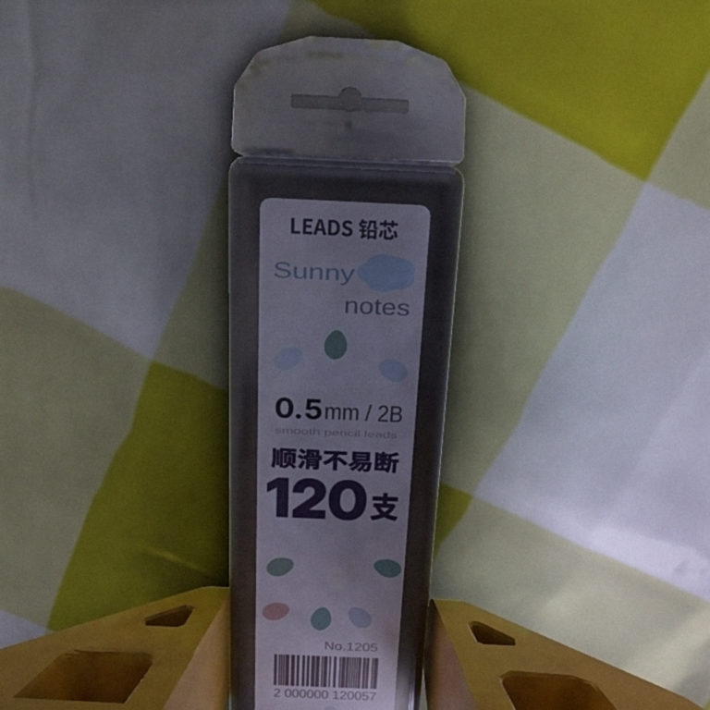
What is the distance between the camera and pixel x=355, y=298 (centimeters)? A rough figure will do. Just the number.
8

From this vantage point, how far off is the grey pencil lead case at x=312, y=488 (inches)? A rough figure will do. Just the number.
3

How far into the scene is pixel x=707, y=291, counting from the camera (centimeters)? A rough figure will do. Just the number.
9

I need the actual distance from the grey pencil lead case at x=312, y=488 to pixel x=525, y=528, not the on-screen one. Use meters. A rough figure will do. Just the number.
0.04

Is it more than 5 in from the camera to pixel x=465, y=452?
No.

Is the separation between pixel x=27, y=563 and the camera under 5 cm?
No.

